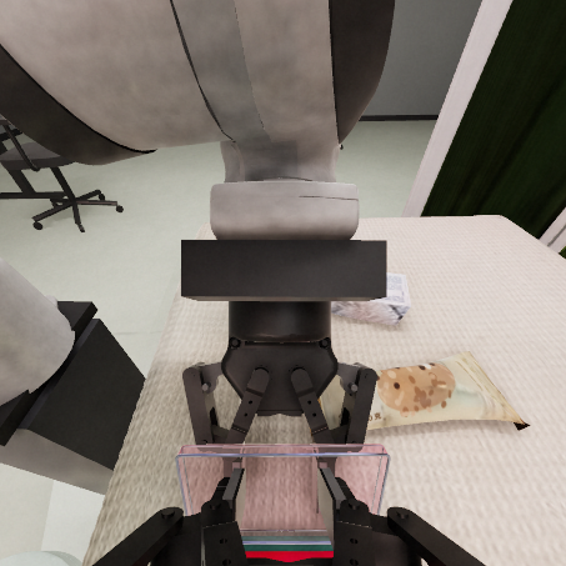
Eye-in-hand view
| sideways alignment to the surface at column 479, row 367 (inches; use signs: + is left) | -8 |
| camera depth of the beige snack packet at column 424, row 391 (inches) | 9 |
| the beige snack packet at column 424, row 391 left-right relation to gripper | right |
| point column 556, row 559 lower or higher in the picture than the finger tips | lower |
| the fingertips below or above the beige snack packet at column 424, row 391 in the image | below |
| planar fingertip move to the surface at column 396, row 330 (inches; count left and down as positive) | [-6, -4] |
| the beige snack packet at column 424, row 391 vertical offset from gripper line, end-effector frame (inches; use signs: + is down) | -2 |
